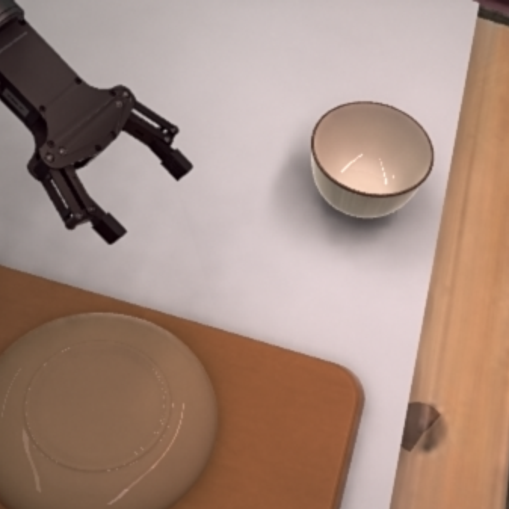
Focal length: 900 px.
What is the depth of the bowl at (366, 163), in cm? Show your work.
Real span ~ 11.7 cm
Opposite edges: (311, 159), (433, 159)
Span in the image = 433 - 311 = 122 px
Depth = focal length * real span / span in the image = 900 * 11.7 / 122 = 86.3 cm
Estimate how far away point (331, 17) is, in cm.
100.8
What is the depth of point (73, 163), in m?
0.597
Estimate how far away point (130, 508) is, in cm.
64.3
